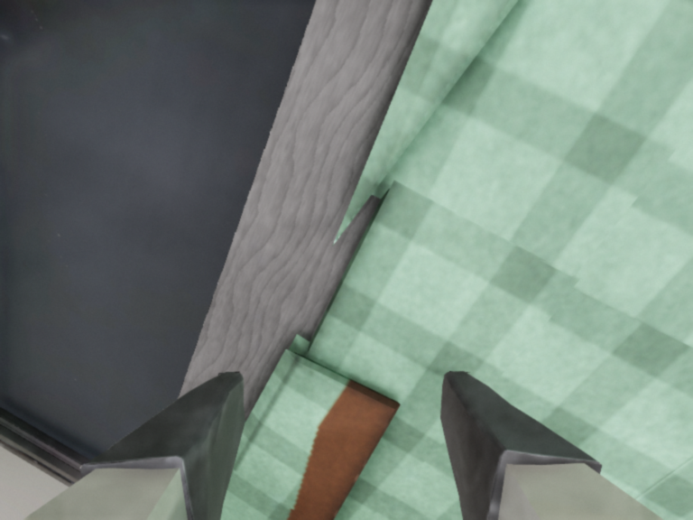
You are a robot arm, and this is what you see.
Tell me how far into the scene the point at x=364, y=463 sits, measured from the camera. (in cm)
18.3 cm
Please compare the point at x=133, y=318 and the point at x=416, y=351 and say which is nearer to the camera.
the point at x=416, y=351
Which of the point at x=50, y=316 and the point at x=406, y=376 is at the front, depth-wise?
the point at x=406, y=376
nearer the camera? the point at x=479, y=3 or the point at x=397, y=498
the point at x=479, y=3
